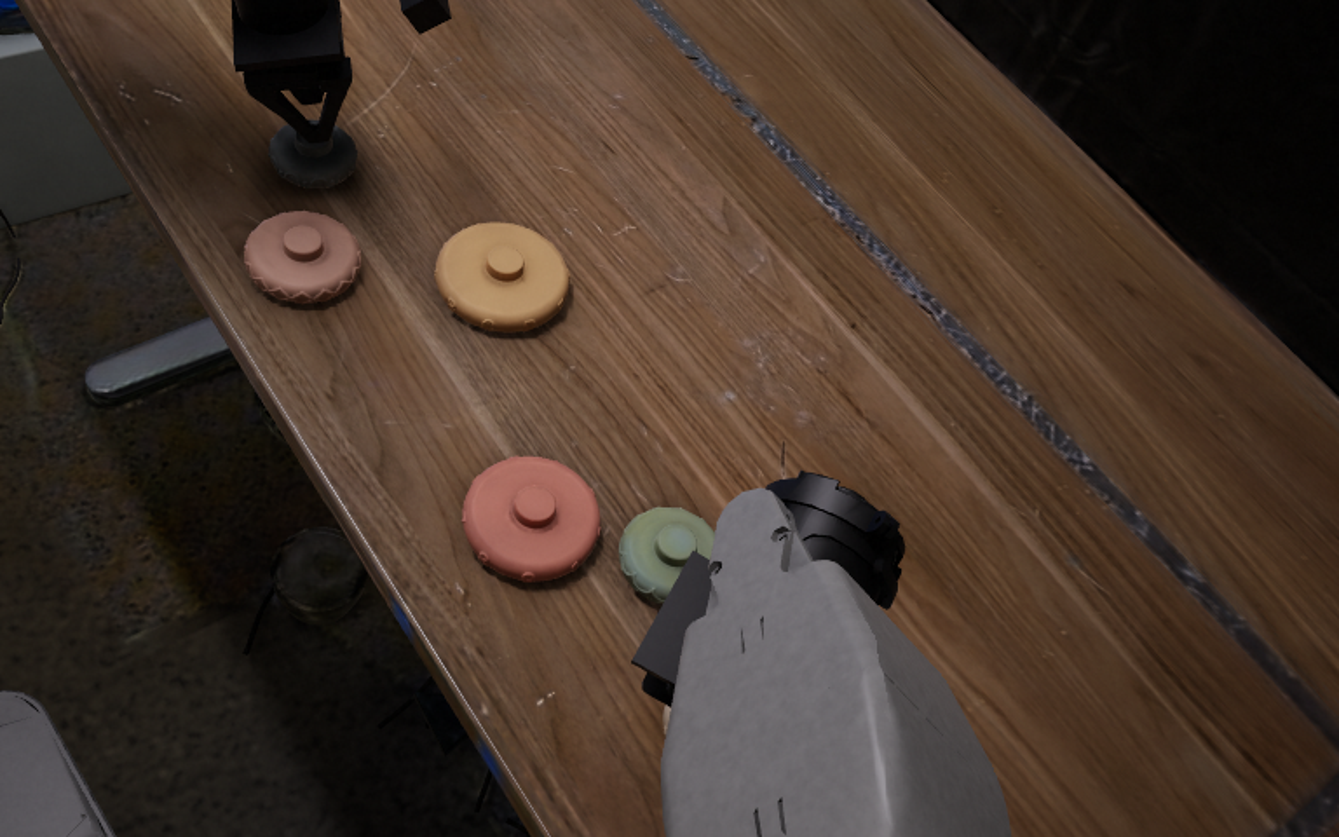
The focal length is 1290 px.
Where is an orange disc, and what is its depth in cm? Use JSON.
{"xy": [536, 278], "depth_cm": 89.9}
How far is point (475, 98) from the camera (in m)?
1.014
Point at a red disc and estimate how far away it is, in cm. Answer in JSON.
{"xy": [509, 497], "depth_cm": 79.4}
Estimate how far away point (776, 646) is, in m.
0.445
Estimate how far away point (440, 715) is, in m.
1.597
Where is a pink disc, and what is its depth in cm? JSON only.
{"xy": [319, 251], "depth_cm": 86.5}
